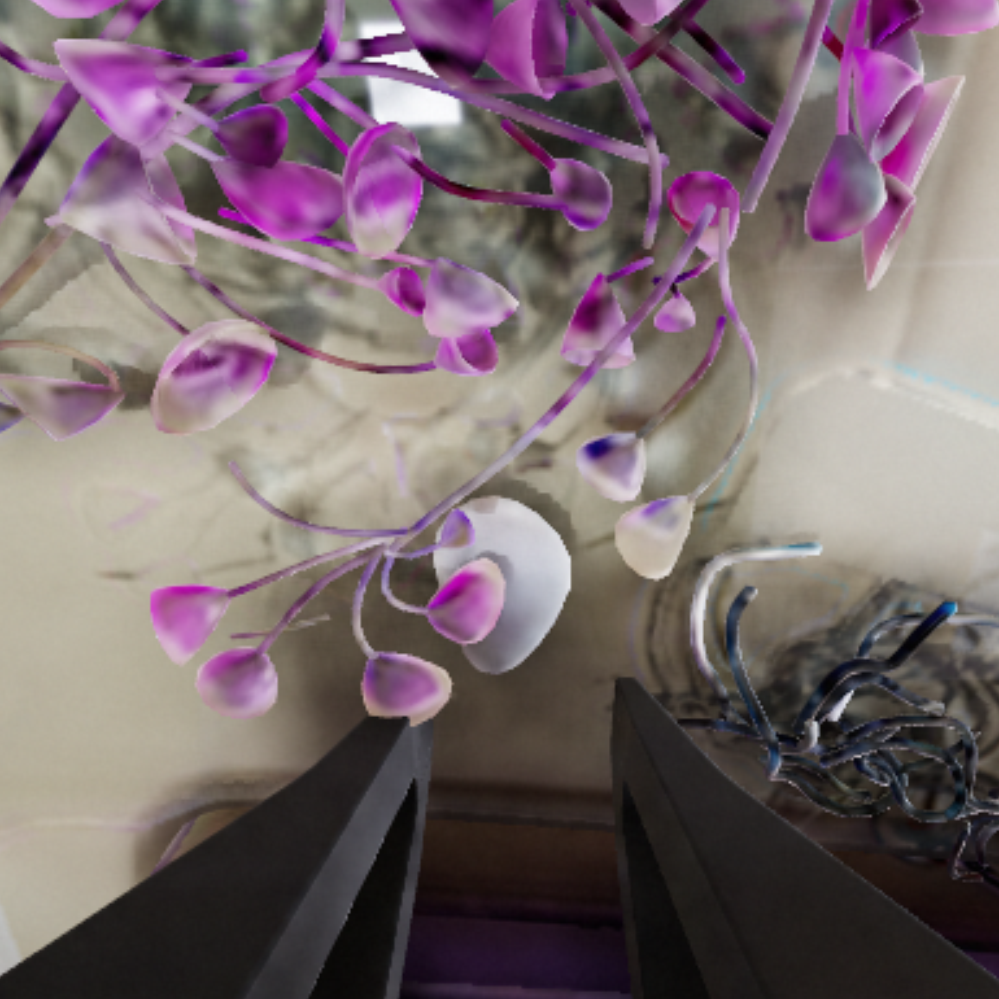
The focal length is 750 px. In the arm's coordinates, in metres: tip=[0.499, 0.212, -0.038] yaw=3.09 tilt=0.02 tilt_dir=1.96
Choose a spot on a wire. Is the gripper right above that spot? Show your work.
Wire: pixel (714, 678)
Spot straight below the gripper: (523, 664)
Offset right in the picture ≈ 0.031 m
Offset up in the picture ≈ 0.001 m
Picture right, in the arm's axes = (cos(yaw), sin(yaw)) = (cos(3.09), sin(3.09)) = (-0.999, 0.052)
Picture up, in the arm's axes = (-sin(yaw), cos(yaw)) = (-0.052, -0.999)
Move = offset right · picture right + offset up · picture up = 0.031 · (-0.999, 0.052) + 0.001 · (-0.052, -0.999) = (-0.031, 0.001) m
Goal = tip + move = (0.499, 0.212) + (-0.031, 0.001) = (0.468, 0.213) m
Length of the move = √((-0.031)² + 0.001²) = 0.031 m
Lined up (within 0.02 m)? 0.031 ≥ 0.02, so no
